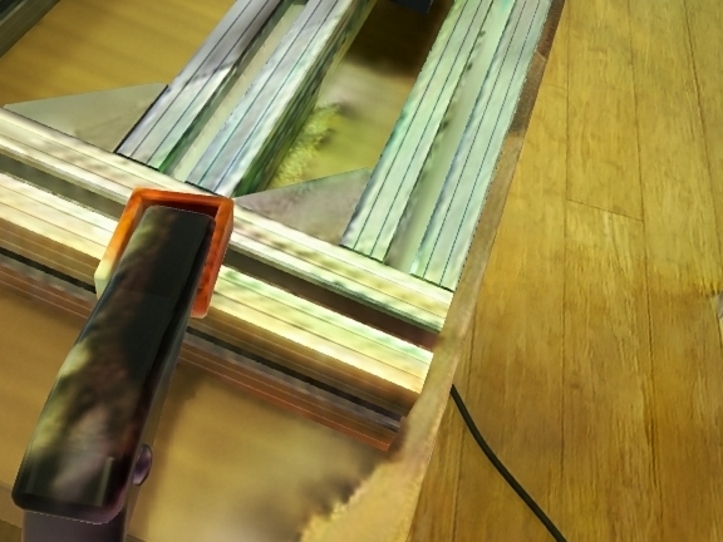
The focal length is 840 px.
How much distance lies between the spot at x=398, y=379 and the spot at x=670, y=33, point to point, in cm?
179.9
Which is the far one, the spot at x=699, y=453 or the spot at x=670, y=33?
spot at x=670, y=33
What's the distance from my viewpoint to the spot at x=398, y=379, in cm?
22.8
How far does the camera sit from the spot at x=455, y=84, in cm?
30.9
